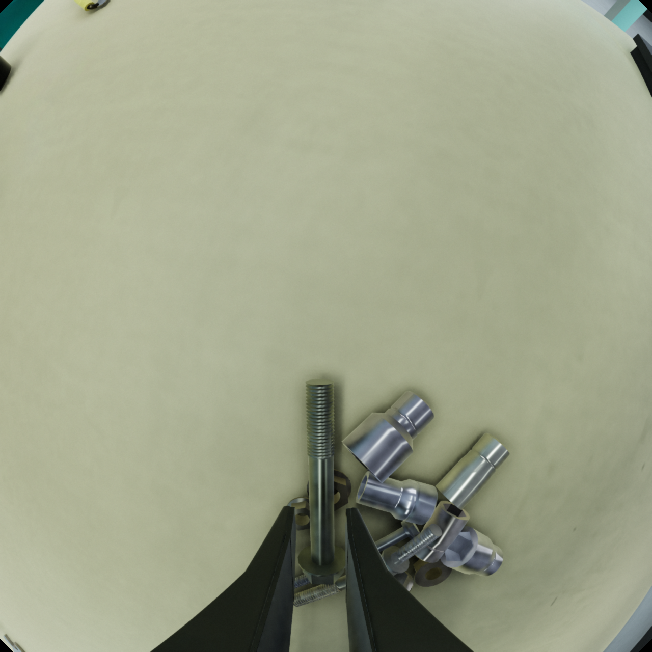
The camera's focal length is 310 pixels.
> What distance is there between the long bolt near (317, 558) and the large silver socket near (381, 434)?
approximately 5.0 cm
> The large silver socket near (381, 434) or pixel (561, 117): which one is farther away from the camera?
pixel (561, 117)
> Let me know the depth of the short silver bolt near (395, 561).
approximately 8.5 cm
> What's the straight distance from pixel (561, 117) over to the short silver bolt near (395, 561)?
approximately 21.1 cm
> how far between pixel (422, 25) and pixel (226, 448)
approximately 21.2 cm
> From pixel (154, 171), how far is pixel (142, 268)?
approximately 3.9 cm
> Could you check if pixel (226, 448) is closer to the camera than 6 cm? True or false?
false
